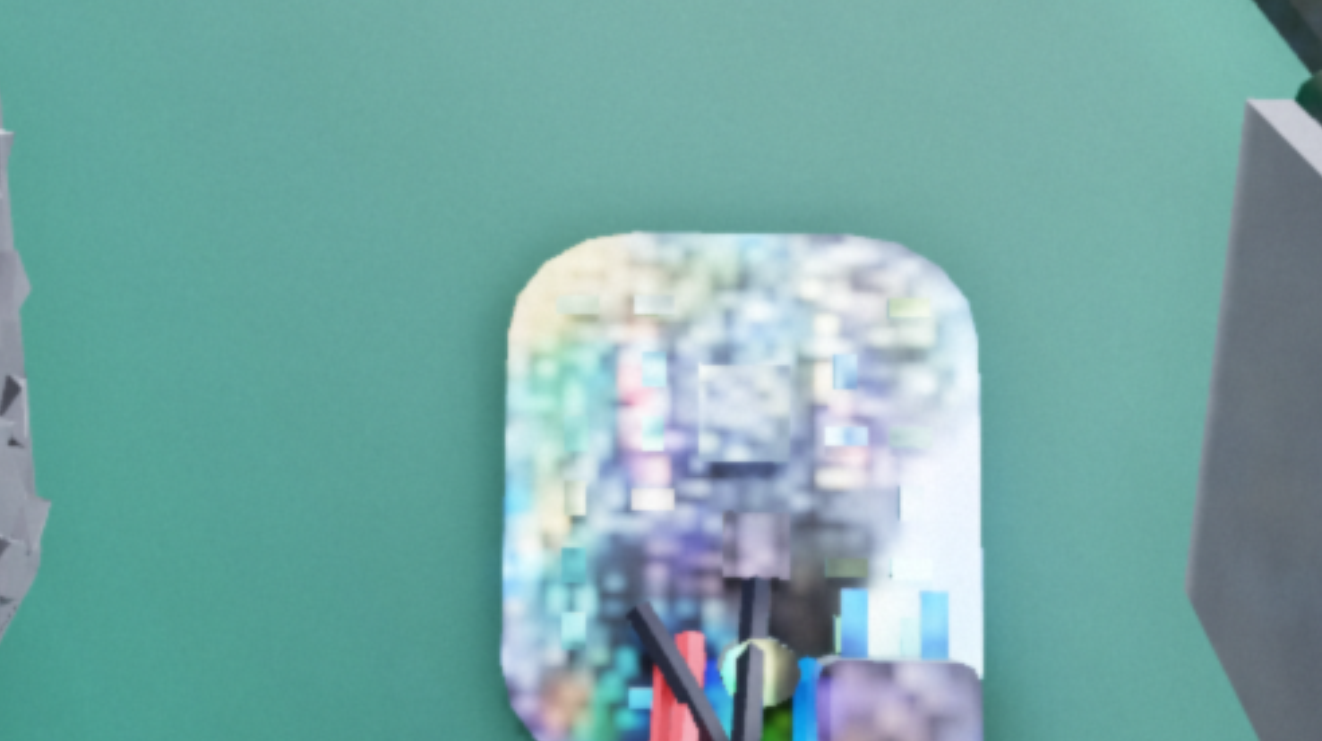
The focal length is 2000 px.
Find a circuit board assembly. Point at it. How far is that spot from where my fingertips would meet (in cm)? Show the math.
Where the fingertips would meet: at (615, 336), depth ≈ 9.1 cm
Circuit board assembly: at (694, 575), depth ≈ 15.5 cm
Forward = object depth - fingertip depth = 15.5 - 9.1 = 6.4 cm
Right of the fingertips ≈ 0.7 cm
Down from the fingertips ≈ 2.3 cm
Total distance = √(forward² + right² + down²) = √(6.4² + 0.7² + 2.3²) = 6.8 cm
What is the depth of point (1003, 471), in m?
0.158
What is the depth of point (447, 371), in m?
0.160
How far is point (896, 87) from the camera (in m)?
0.163
